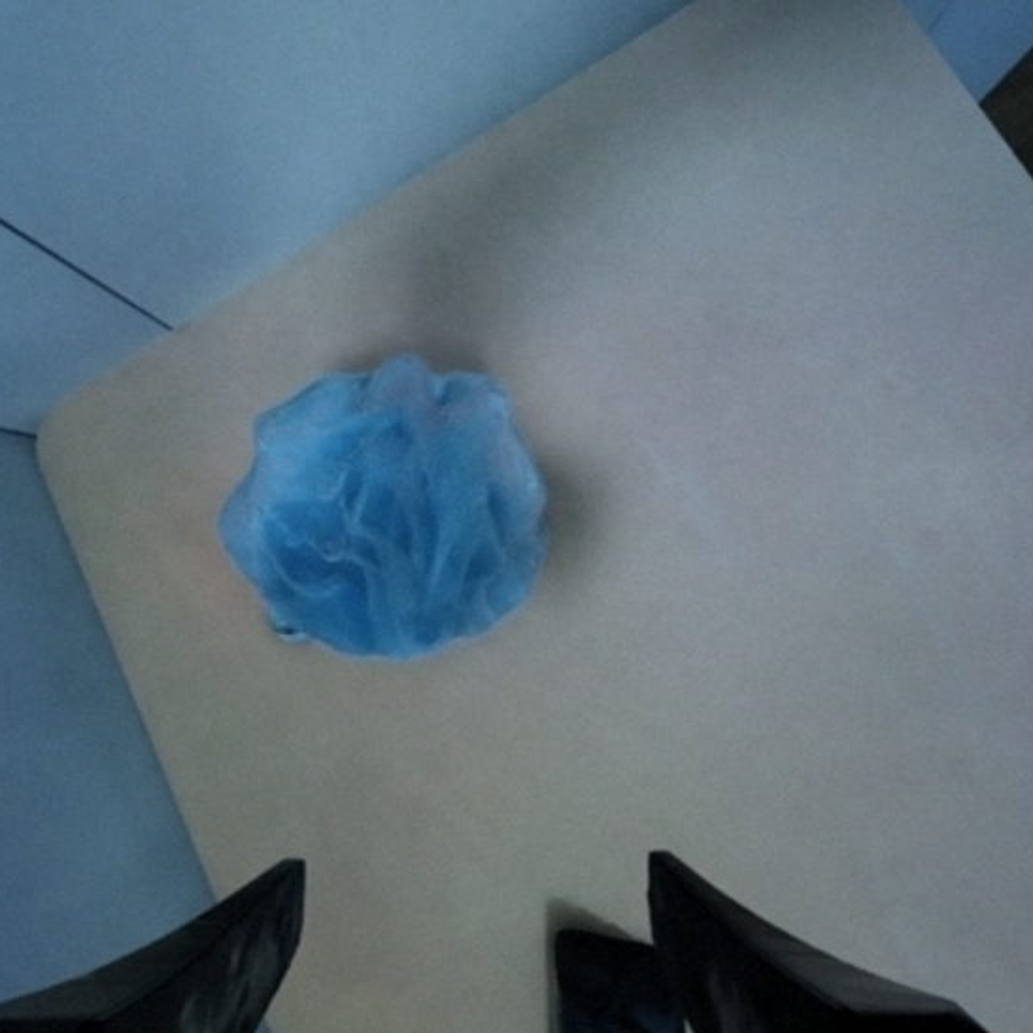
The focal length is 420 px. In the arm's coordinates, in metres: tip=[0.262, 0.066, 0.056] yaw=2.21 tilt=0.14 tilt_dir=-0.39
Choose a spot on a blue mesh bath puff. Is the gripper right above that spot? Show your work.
Blue mesh bath puff: pixel (354, 469)
Going straight down, the gripper lands at: (507, 729)
Offset right in the picture ≈ -0.049 m
Offset up in the picture ≈ 0.131 m
Picture right, in the arm's axes = (cos(yaw), sin(yaw)) = (cos(2.21), sin(2.21)) = (-0.597, 0.803)
Picture up, in the arm's axes = (-sin(yaw), cos(yaw)) = (-0.803, -0.597)
Move = offset right × picture right + offset up × picture up = -0.049 × (-0.597, 0.803) + 0.131 × (-0.803, -0.597) = (-0.076, -0.118) m
New position = tip + move = (0.262, 0.066) + (-0.076, -0.118) = (0.186, -0.052) m
Distance to move = √((-0.076)² + (-0.118)²) = 0.140 m
Lined up (within 0.02 m)? 0.140 ≥ 0.02, so no
